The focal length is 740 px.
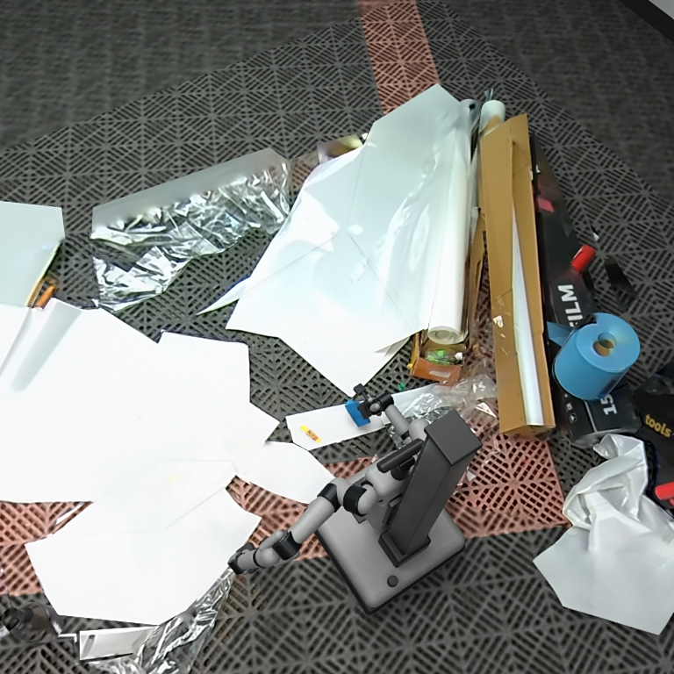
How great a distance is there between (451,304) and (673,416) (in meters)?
1.107

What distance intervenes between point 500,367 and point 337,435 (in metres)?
0.804

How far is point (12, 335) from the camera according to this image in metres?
3.439

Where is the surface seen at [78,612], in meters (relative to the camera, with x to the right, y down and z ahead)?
(-0.952, 1.013, 2.727)

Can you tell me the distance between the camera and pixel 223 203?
3911 millimetres

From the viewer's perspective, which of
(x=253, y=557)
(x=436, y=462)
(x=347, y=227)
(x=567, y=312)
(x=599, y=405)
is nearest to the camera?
(x=436, y=462)

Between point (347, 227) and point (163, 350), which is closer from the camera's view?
point (163, 350)

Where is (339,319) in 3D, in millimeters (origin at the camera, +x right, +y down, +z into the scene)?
(11, -86, 3547)

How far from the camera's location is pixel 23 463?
3127 mm

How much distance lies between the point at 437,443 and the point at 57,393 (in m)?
2.008

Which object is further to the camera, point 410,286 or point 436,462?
point 410,286

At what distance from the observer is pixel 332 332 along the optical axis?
11.548 feet

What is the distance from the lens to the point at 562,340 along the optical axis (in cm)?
339.9

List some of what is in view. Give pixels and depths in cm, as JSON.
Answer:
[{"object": "unrolled white film", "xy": [376, 255], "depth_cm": 360.1}, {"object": "long narrow box", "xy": [527, 328], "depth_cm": 341.5}, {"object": "blue roll", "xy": [591, 367], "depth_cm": 305.0}, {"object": "white sheet", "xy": [95, 559], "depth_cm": 285.5}, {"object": "crumpled silver film", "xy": [129, 276], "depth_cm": 362.8}]

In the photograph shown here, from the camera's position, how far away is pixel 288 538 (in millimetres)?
2460

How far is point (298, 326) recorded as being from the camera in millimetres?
3543

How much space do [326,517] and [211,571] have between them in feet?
2.285

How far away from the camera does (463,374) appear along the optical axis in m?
3.469
